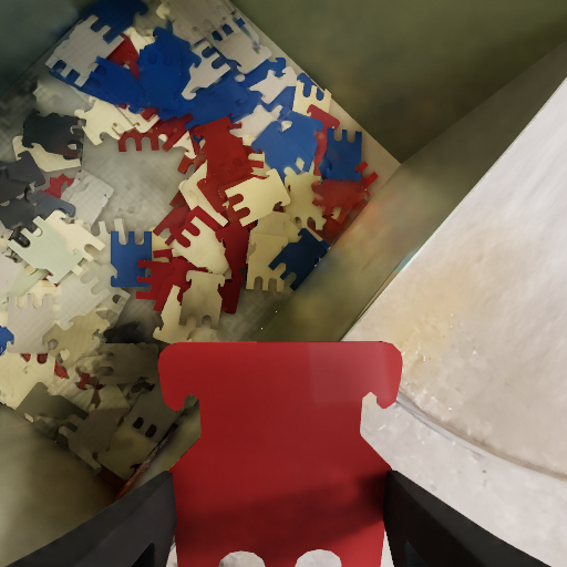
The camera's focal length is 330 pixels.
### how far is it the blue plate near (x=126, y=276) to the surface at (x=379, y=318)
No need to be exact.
approx 16 inches

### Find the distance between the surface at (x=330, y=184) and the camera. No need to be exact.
20 inches.

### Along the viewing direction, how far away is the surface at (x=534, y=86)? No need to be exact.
Looks like 10 inches.

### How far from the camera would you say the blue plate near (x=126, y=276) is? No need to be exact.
It's roughly 18 inches from the lens.

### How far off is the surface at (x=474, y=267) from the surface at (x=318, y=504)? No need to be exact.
approx 25 inches

